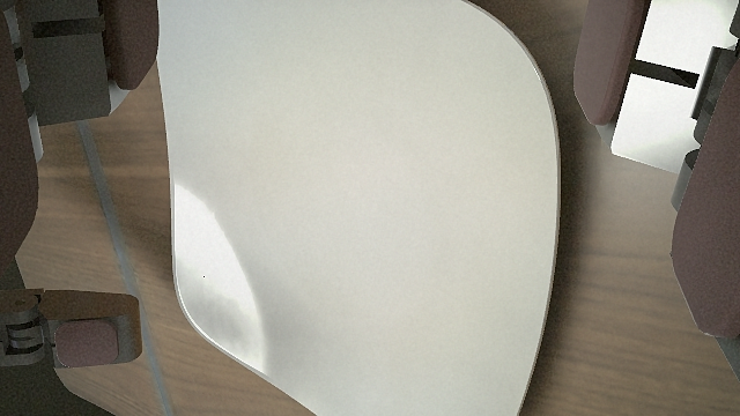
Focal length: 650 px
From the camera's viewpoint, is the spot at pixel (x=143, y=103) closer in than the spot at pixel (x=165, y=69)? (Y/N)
N
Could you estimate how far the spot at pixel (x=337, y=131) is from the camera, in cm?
26.8 cm
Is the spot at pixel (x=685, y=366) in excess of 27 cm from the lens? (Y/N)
N
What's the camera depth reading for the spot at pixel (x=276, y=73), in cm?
27.8 cm
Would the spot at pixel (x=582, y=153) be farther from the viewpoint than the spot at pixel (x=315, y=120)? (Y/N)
N
